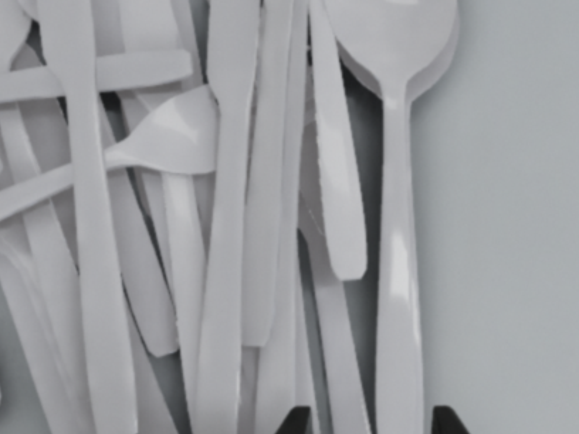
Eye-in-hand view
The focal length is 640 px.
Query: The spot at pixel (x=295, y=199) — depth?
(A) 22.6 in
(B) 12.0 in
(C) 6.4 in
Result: C
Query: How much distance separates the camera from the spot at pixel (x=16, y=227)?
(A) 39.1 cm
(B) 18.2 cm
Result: B
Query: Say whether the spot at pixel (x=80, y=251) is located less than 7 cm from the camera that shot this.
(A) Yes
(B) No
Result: B
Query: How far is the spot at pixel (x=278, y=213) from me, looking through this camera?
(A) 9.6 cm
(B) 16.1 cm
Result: B
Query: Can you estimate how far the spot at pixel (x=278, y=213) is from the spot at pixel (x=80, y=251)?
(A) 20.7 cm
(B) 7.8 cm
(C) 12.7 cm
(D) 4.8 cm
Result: D
